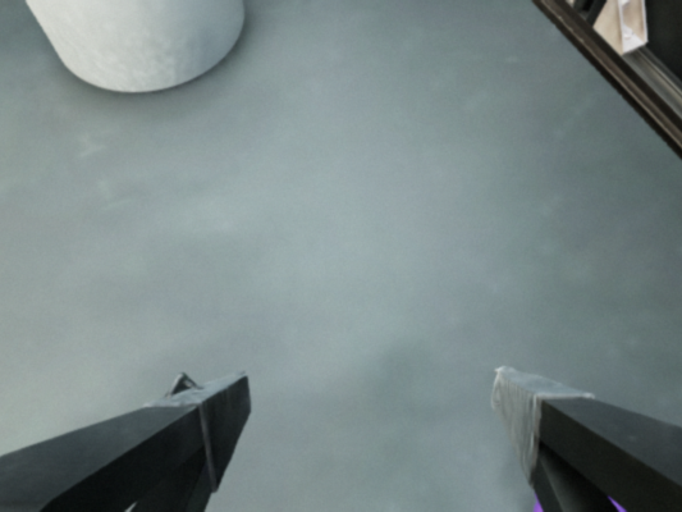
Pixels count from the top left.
Q: Need depth of the spot at (344, 480) from the camera. (in millimetres)
A: 213 millimetres
Q: Would you say the spot at (627, 280) sits under 380 millimetres away from the camera?
A: yes
Q: Estimate the distance from the camera to the spot at (541, 336). (in millimetres)
A: 235 millimetres
